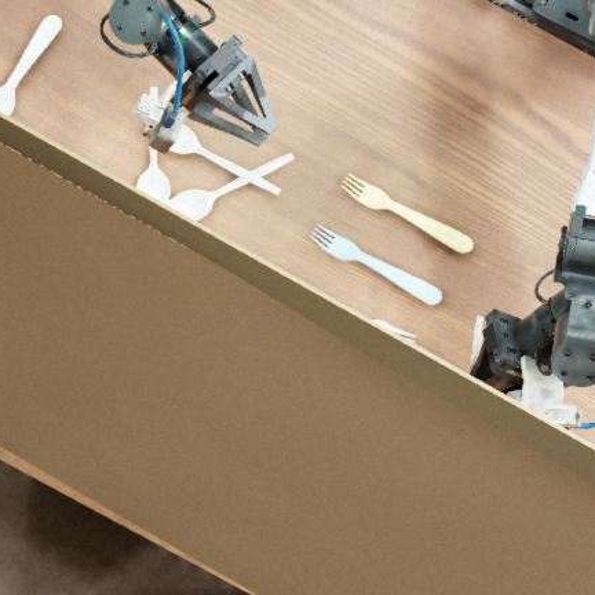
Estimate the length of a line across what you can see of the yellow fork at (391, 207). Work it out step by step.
Actual size ≈ 15.6 cm
Edges: (345, 184), (472, 247)
Apparent size = √((472 − 345)² + (247 − 184)²) = 142 px
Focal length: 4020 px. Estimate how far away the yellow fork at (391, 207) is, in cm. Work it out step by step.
Distance = focal length × actual size ÷ apparent size = 4020 × 15.6 ÷ 142 = 441.6 cm
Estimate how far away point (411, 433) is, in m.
3.634
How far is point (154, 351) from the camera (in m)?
3.818
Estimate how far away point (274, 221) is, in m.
4.421
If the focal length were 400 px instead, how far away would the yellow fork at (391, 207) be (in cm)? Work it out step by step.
Distance = focal length × actual size ÷ apparent size = 400 × 15.6 ÷ 142 = 43.9 cm
